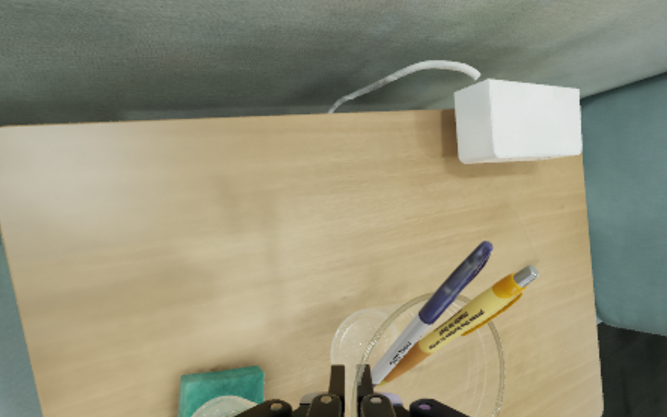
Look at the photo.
How far is the purple capped pen near (426, 313) from where the picture was taken?
Answer:
177 mm
Distance of the white power strip near (536, 131) from camera < 730 mm? Reply YES or NO.
Answer:
YES
Guess how far the spot at pixel (521, 185) is from the lens.
Answer:
470 mm
Not the pixel distance, the real one: how far is the yellow pen near (478, 318) from the white power strip near (536, 131)?
Answer:
251 mm
closer one? the yellow pen near (478, 318) / the spot at pixel (524, 166)
Answer:
the yellow pen near (478, 318)
Estimate depth: the spot at pixel (325, 401).
Answer:
143 mm
Between the spot at pixel (181, 283) and the spot at pixel (449, 175), how much farther out is the latter?
Answer:
126 mm
Distance from camera to the spot at pixel (89, 265): does it exceed 110 mm? Reply YES or NO.
Answer:
YES
